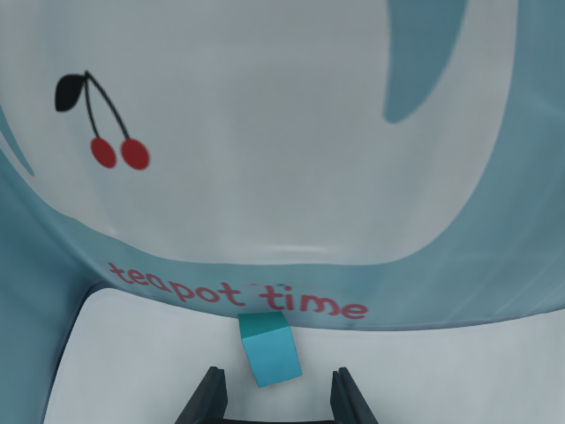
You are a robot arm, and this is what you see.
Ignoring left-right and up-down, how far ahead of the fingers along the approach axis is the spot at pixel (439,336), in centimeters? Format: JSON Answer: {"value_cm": 5.3}
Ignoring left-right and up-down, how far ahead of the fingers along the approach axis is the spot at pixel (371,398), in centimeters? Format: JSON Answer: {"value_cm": 2.9}
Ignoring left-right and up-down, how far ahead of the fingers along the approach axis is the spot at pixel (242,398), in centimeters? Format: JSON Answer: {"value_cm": 3.2}
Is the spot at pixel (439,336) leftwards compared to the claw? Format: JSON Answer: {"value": false}
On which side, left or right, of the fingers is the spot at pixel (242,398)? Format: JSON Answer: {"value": "left"}
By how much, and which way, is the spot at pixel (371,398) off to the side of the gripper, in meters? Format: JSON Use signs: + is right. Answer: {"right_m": 0.060}
